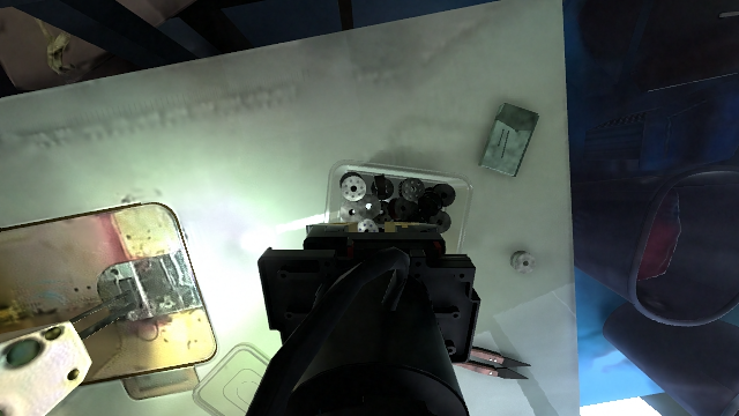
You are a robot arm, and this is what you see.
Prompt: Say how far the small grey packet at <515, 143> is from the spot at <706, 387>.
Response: about 122.0 cm

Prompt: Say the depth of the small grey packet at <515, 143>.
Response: about 21.7 cm

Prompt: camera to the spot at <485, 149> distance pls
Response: about 21.9 cm

